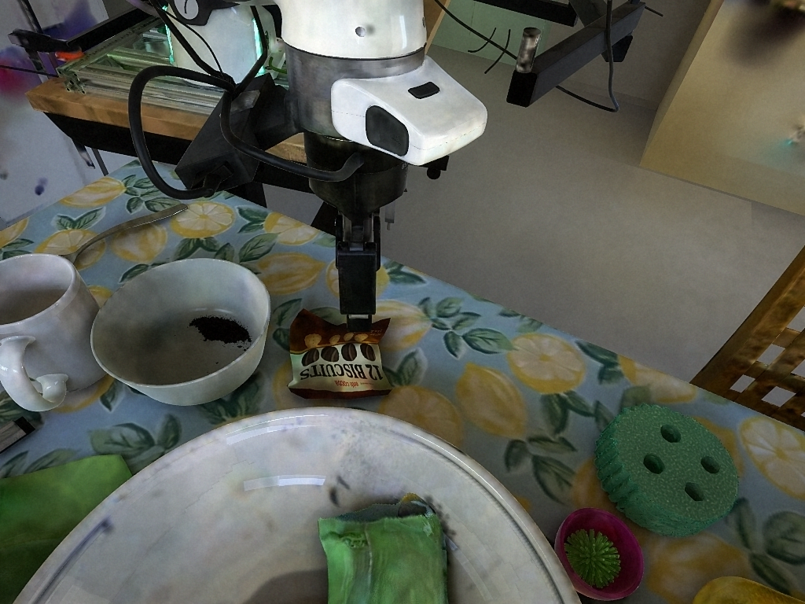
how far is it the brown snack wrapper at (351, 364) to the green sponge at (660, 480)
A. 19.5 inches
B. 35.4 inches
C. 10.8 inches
C
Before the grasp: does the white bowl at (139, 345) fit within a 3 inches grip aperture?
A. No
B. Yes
A
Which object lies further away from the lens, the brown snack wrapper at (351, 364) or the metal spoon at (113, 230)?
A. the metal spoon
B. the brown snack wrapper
A
